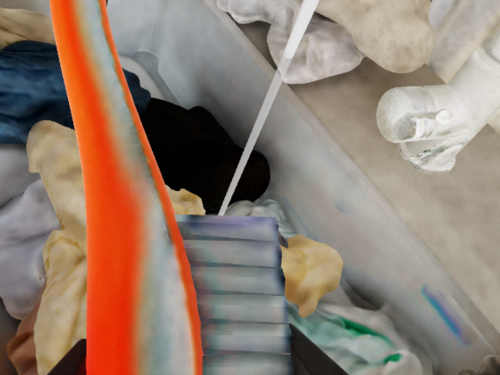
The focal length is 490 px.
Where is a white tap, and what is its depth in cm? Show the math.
Position in the image: (434, 156)
Endpoints: (406, 161), (498, 54)
Span in the image = √((498 - 406)² + (161 - 54)²) = 141 px
Physical span ≈ 10.3 cm
Distance = focal length × physical span / span in the image = 490 × 10.3 / 141 = 35.8 cm
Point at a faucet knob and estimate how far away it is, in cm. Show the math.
Position in the image: (407, 112)
Endpoints: (412, 86), (416, 140)
Span in the image = √((416 - 412)² + (140 - 86)²) = 54 px
Physical span ≈ 3.8 cm
Distance = focal length × physical span / span in the image = 490 × 3.8 / 54 = 34.5 cm
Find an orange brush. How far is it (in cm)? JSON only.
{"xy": [183, 297], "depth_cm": 9.4}
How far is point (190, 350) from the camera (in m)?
0.090
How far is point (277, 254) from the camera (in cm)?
10.6
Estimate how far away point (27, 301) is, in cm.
40.4
